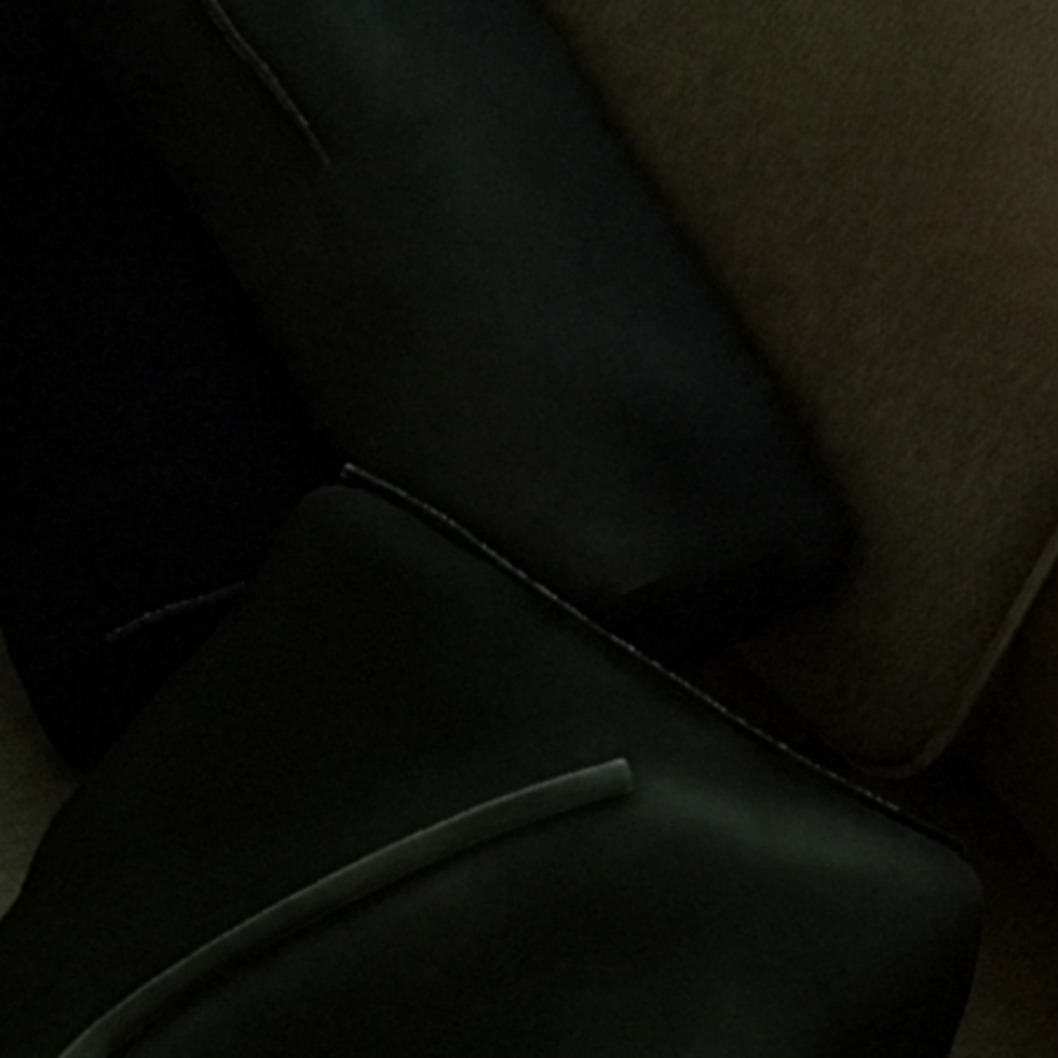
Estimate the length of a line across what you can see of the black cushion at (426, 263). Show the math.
Physical size ≈ 16.7 cm
Edges: (278, 356), (621, 143)
Apparent size = √((621 − 278)² + (356 − 143)²) = 404 px
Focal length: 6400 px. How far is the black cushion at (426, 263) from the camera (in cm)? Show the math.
Distance = focal length × physical size / apparent size = 6400 × 16.7 / 404 = 264.6 cm
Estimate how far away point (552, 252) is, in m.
2.60
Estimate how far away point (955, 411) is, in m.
2.57
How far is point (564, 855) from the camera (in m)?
2.41
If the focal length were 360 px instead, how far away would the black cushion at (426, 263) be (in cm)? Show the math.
Distance = focal length × physical size / apparent size = 360 × 16.7 / 404 = 14.9 cm
